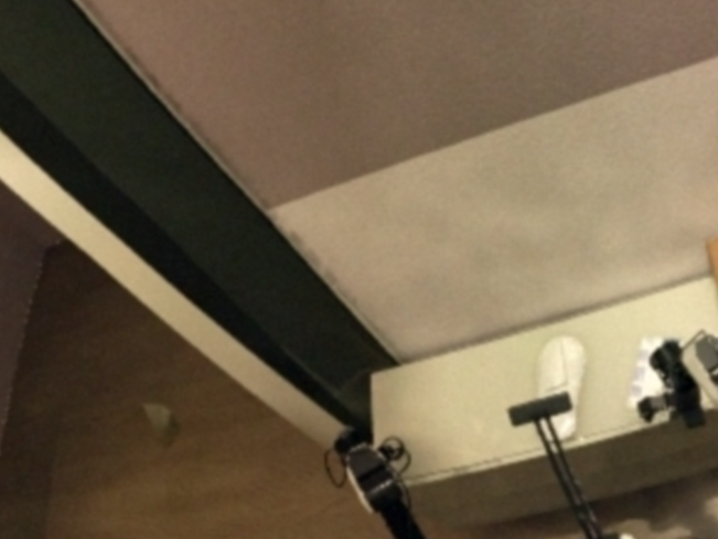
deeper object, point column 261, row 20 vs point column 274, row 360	Point column 274, row 360
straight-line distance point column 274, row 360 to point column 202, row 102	1.03 m
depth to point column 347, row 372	2.18 m
